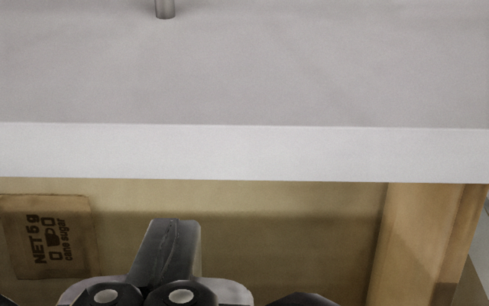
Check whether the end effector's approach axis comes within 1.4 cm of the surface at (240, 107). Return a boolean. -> False
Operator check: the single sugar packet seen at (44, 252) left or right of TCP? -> Left
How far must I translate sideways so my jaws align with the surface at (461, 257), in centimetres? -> Right by 9.8 cm
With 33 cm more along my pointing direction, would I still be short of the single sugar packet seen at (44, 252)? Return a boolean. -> False
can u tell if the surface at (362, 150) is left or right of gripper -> Right
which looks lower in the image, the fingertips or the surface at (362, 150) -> The fingertips
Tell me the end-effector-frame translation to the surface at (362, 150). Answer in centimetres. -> Right by 5.0 cm, up by 2.1 cm and forward by 2.5 cm
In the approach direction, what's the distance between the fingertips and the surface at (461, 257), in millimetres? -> 67 mm
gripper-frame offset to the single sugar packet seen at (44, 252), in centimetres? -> Left by 9.6 cm, down by 7.4 cm and forward by 16.9 cm
